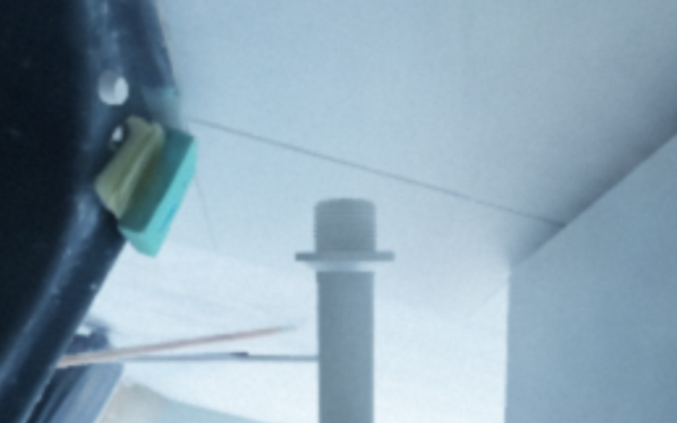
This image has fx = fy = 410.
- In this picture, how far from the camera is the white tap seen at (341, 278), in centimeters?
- 12.1 cm
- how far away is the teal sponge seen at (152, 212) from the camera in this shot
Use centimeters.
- 37.4 cm
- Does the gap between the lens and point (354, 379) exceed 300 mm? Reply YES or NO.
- NO
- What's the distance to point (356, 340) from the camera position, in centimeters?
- 12.0 cm
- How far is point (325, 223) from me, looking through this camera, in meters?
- 0.125 m
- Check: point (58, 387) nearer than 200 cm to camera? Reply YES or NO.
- YES
